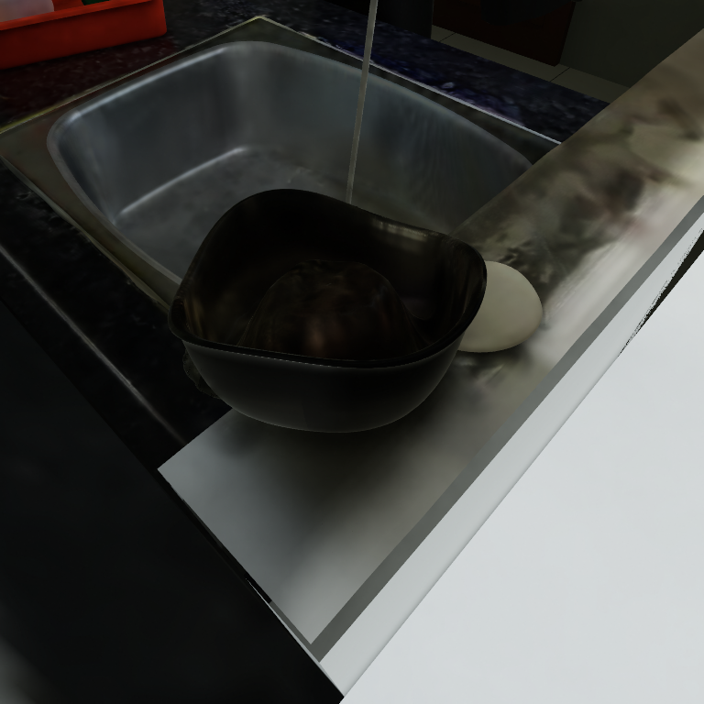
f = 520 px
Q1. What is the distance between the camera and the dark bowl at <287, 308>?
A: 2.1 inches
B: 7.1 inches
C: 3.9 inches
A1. B

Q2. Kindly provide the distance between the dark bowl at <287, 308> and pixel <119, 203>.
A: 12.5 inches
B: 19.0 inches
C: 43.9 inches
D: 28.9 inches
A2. D

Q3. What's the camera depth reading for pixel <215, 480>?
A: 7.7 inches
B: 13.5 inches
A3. A

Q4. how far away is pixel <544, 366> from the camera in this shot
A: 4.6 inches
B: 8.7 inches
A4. B

